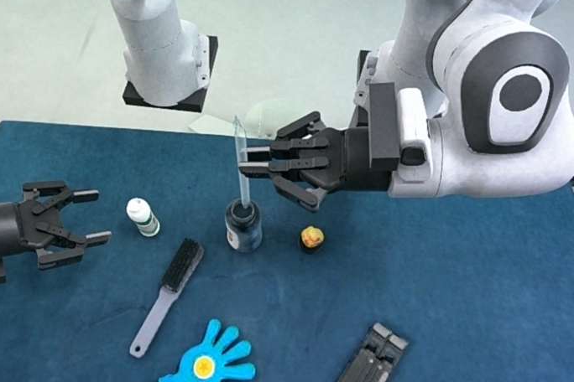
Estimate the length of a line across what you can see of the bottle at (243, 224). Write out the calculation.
True size: about 5.5 cm
Edge pixels: (226, 226), (260, 224)
Apparent size = sqrt((260 - 226)^2 + (226 - 224)^2) = 34 px
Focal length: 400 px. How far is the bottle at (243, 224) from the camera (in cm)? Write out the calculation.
Distance = focal length * true size / apparent size = 400 * 5.5 / 34 = 64.7 cm
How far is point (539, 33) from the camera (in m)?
0.340
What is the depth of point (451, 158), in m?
0.404
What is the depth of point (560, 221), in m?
0.739
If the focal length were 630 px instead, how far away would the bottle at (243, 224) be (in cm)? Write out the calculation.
Distance = focal length * true size / apparent size = 630 * 5.5 / 34 = 101.9 cm
